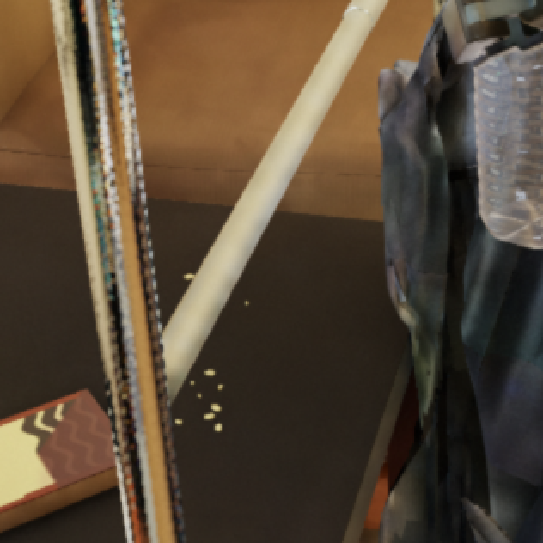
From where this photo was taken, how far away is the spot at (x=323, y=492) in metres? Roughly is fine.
By my estimate, the spot at (x=323, y=492) is 1.2 meters from the camera.
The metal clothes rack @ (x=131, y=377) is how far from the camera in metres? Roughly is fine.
In this image, the depth of the metal clothes rack @ (x=131, y=377) is roughly 0.6 meters.
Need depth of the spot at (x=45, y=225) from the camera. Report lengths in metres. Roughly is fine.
In this image, the depth of the spot at (x=45, y=225) is roughly 1.5 meters.
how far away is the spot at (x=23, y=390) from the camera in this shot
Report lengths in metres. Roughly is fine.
Along the camera's viewing axis, the spot at (x=23, y=390) is 1.3 meters out.
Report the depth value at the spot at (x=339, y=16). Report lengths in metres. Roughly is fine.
In camera coordinates, the spot at (x=339, y=16) has a depth of 1.9 meters.
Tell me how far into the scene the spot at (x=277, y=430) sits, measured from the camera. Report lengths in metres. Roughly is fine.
The camera is separated from the spot at (x=277, y=430) by 1.3 meters.
